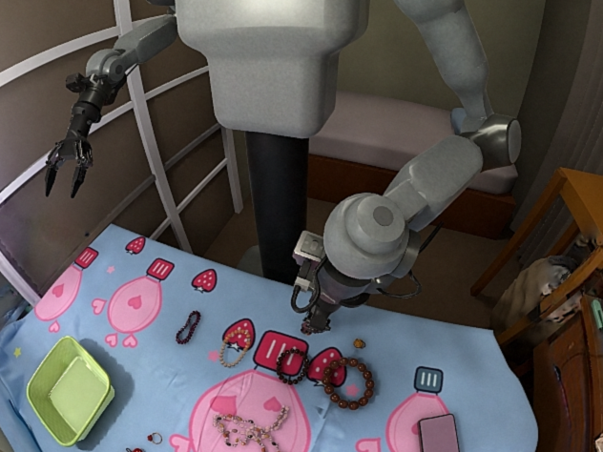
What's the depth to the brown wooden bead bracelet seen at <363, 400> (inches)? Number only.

16.7

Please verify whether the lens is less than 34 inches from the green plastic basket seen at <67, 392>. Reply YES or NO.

YES

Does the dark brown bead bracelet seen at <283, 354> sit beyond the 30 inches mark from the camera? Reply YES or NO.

NO

